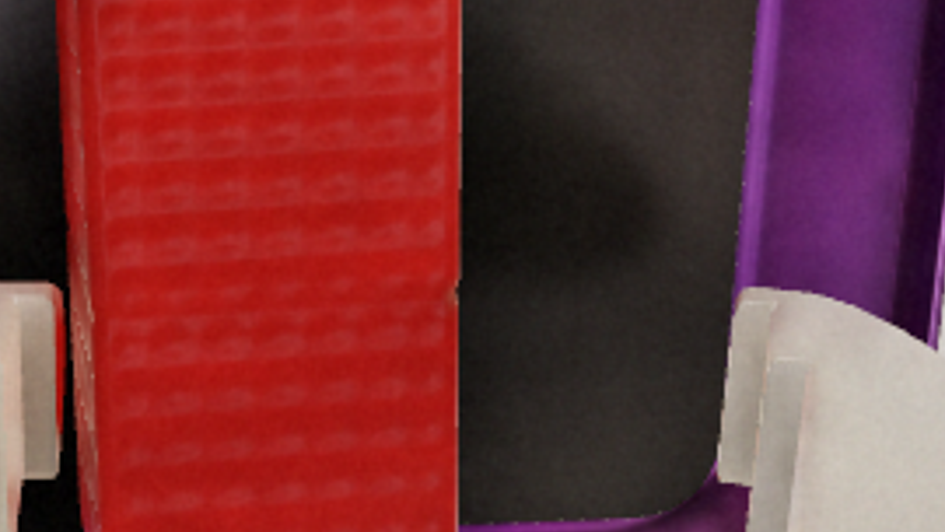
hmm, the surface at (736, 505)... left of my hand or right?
Right for the surface at (736, 505).
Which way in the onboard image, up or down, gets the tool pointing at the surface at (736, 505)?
Down.
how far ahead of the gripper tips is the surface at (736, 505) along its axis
Around 1.0 centimetres to go.
